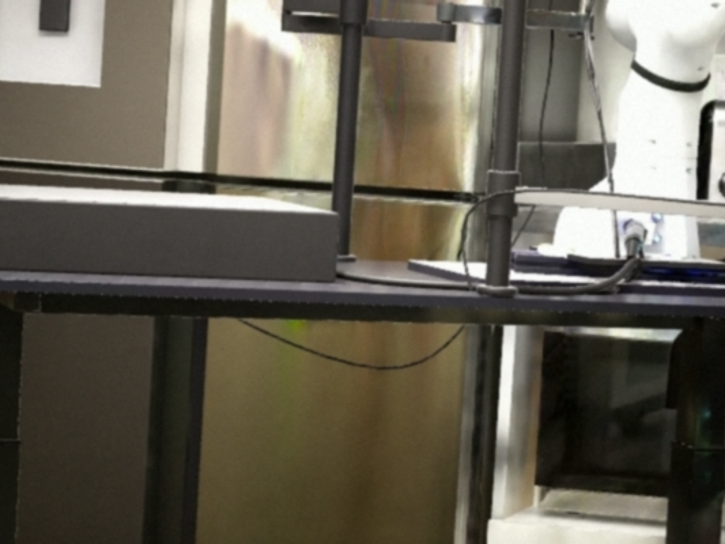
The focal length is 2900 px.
[request] Check which of the spot at pixel [644, 135] and the spot at pixel [550, 161] is farther from the camera.
[reply] That's the spot at pixel [550, 161].
[request] What's the distance from my viewpoint to the spot at pixel [571, 19] (metres)?
[reply] Close to 4.23 m.
[request] Work out how far the spot at pixel [480, 6] is from the camera's viewpoint. In metres, please.
[reply] 4.18 m from the camera.
[request] What's the depth of the spot at pixel [316, 79] in this frame (metres)?
[reply] Depth: 4.42 m.
[request] the camera and the spot at pixel [280, 475] less than 9 m apart? (yes/no)
[reply] Yes.
[request] Checking: how far is the spot at pixel [150, 521] from my camera right now (metres)?
[reply] Roughly 4.57 m from the viewpoint.
